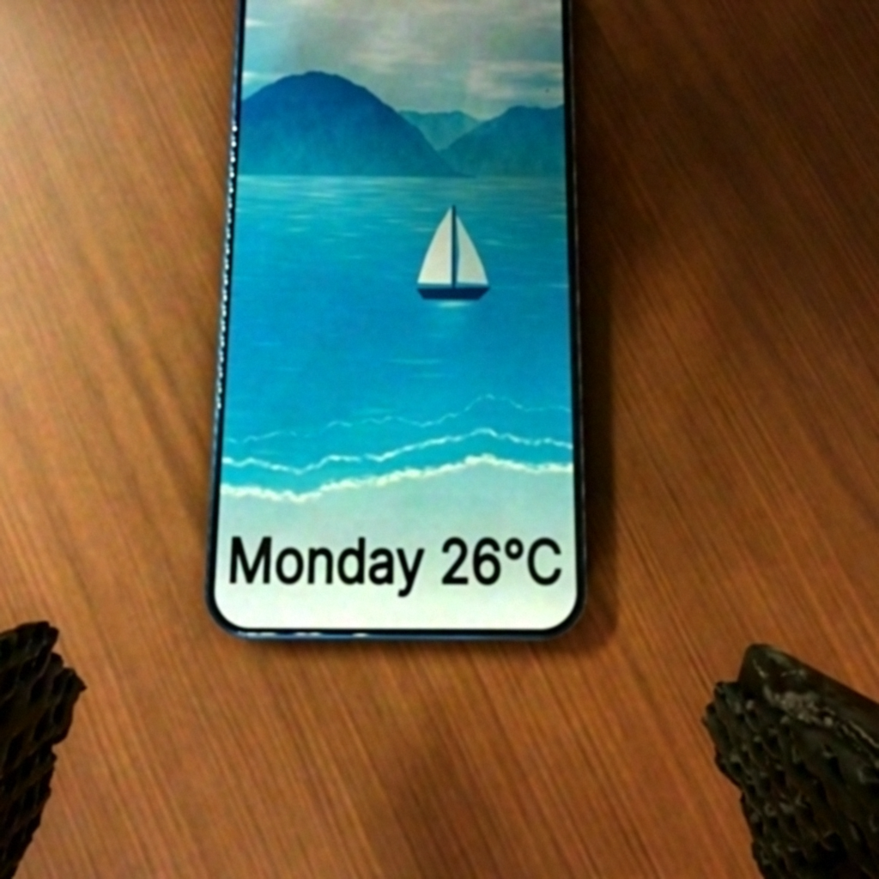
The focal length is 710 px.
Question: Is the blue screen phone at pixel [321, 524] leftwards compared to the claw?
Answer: Yep

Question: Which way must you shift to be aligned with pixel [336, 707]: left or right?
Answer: Left, no doubt.

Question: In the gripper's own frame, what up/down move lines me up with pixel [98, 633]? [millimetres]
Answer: You'd move 31 mm down.

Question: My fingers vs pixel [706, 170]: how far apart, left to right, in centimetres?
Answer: Probably 7.3 cm to the right.

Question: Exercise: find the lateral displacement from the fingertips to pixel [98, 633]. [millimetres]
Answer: Something like 64 mm to the left.

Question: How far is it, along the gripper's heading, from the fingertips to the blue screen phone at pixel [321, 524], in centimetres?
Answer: I'd say 5.1 cm.

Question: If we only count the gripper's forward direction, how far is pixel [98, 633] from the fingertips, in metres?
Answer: Looks like 0.044 m.

